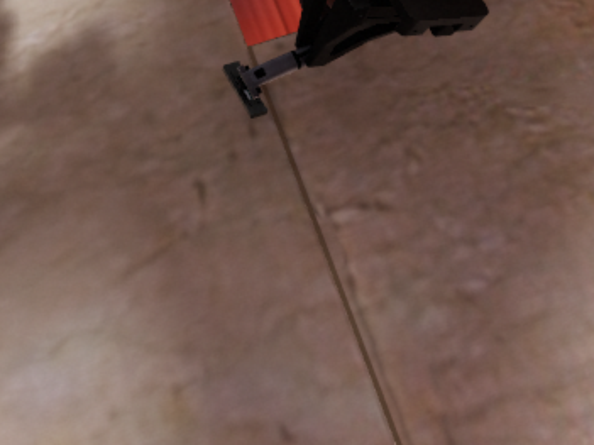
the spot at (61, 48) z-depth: 0.85 meters
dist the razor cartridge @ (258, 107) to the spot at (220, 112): 0.07 meters
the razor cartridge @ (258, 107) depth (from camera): 0.75 meters
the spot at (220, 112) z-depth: 0.82 meters
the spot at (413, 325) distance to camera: 0.73 meters
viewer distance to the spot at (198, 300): 0.75 meters
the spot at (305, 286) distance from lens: 0.75 meters
